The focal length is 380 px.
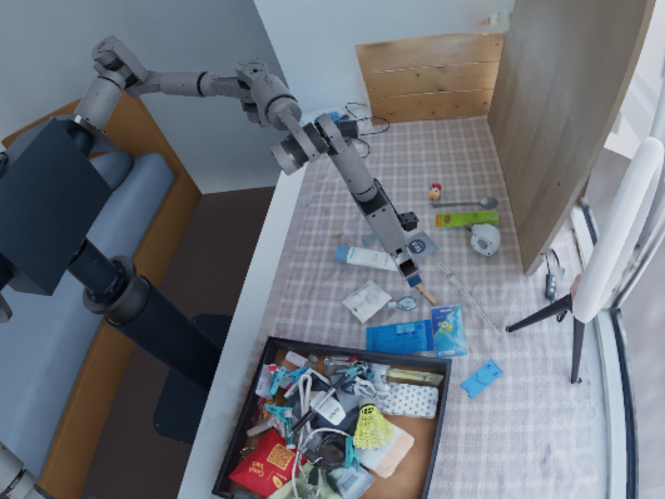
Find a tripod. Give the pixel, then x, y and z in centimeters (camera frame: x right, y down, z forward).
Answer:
(589,291), at (26.3, 4.2, 32.7)

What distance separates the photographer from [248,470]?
55.1 centimetres

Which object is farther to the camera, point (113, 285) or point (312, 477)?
point (113, 285)

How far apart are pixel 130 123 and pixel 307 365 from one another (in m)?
1.888

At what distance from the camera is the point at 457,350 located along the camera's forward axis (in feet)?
2.204

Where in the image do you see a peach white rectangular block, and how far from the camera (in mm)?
(382, 463), 538 mm

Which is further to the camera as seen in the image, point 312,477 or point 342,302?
point 342,302

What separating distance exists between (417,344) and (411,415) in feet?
0.462

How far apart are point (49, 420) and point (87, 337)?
443 mm

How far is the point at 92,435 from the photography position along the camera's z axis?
1402 mm

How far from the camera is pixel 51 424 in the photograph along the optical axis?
1.219 meters

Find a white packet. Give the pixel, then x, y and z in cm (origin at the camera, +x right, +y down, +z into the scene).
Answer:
(366, 307), at (6.9, 11.6, 75.7)

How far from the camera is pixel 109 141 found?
69.3 centimetres

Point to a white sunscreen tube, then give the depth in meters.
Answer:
(387,262), 0.828 meters

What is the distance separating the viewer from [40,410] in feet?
3.856

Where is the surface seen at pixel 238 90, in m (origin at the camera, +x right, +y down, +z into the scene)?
(-0.178, -0.311, 0.684)

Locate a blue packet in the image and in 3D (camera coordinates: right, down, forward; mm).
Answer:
(446,317), at (223, 131, 712)

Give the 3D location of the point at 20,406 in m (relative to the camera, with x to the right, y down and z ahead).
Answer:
(-1.271, 0.676, 1.104)

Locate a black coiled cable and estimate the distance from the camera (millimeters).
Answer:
[333,436], 567 millimeters

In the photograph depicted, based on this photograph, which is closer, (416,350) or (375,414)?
(375,414)

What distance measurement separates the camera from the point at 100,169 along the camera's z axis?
1.859 meters

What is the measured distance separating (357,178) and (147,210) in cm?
175.4

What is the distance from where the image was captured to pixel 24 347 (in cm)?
129.8
